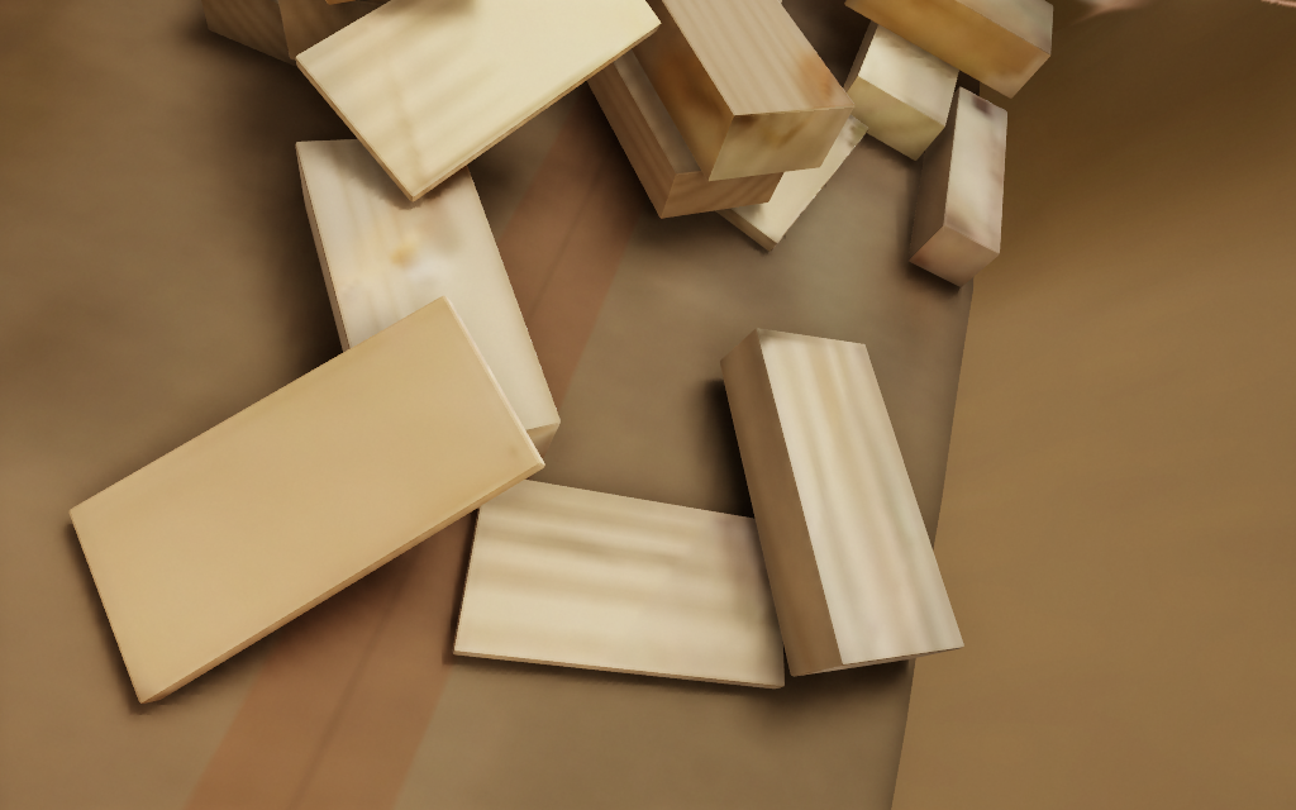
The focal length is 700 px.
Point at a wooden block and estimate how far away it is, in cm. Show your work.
Position in the image: (818, 541)
Edges: (803, 335), (878, 664)
Size in the image = √((878 - 803)² + (664 - 335)²) = 337 px
Actual size ≈ 9.7 cm
Depth = focal length × actual size / size in the image = 700 × 9.7 / 337 = 20.1 cm
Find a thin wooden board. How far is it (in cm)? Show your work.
Position in the image: (336, 504)
Edges: (105, 610), (498, 383)
Size in the image = √((498 - 105)² + (610 - 383)²) = 454 px
Actual size ≈ 9.6 cm
Depth = focal length × actual size / size in the image = 700 × 9.6 / 454 = 14.8 cm
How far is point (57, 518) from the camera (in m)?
0.160
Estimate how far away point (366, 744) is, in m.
0.159
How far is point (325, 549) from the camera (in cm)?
15.1
